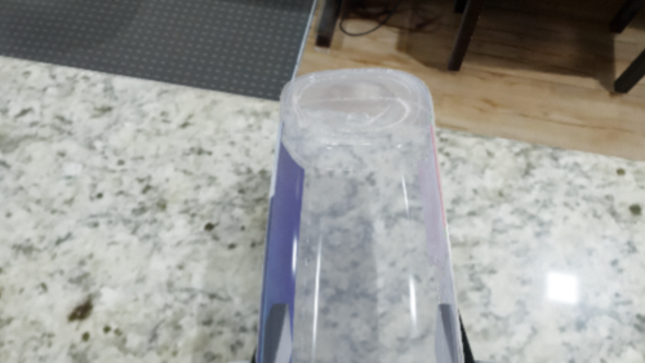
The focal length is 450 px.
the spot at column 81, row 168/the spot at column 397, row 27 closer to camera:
the spot at column 81, row 168
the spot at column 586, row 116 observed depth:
121cm
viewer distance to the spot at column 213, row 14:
142cm
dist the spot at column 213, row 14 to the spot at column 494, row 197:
137cm
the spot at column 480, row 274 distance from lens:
21cm
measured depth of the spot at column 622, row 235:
22cm
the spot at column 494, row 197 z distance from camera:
23cm
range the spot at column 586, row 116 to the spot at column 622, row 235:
118cm
